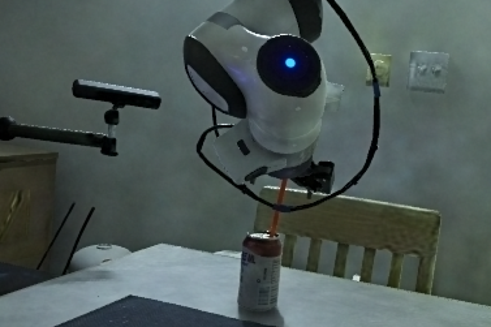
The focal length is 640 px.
the can at [254, 246] maximum length: 13.2 cm.
the can at [254, 246] aperture needed: 6.3 cm.
